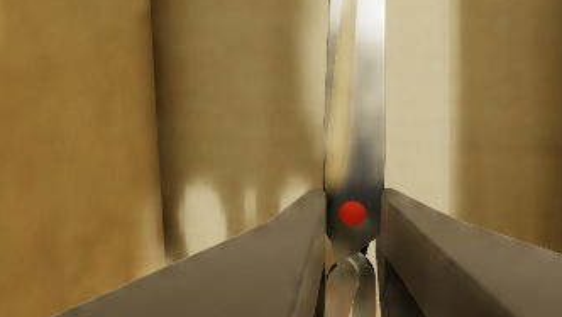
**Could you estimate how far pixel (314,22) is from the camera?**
18.4 cm.

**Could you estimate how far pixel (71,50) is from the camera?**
14.3 cm.

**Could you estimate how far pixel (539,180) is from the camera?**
18.4 cm.

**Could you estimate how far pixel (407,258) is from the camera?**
7.7 cm.

